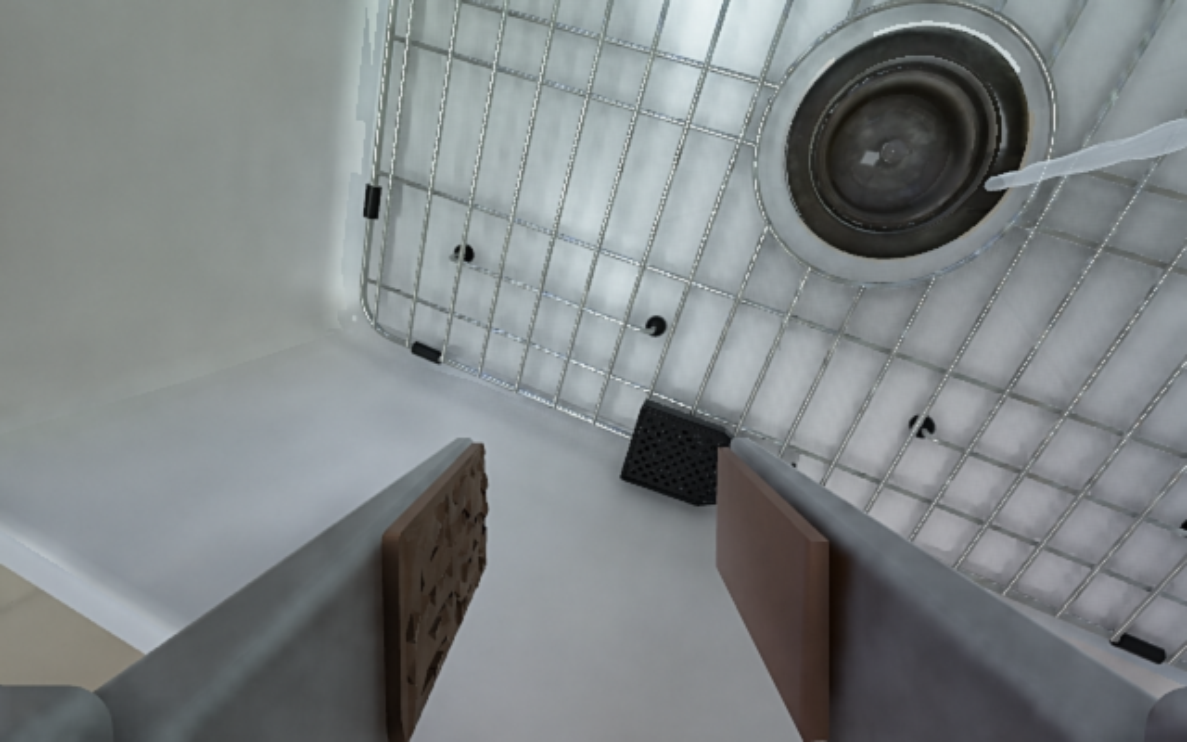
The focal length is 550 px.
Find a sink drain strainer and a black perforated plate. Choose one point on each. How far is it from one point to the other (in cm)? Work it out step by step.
Sink drain strainer: at (911, 156), depth ≈ 29.7 cm
Black perforated plate: at (670, 438), depth ≈ 32.1 cm
Difference in the image plane ≈ 20.1 cm
Depth difference = 32.1 − 29.7 = 2.4 cm
Straight-line distance = √(difference in the image plane² + depth difference²) = √(20.1² + 2.4²) = 20.2 cm
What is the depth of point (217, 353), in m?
0.319
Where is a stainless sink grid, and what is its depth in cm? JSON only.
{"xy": [917, 429], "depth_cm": 28.3}
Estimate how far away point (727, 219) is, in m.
0.306
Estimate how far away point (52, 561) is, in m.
0.195
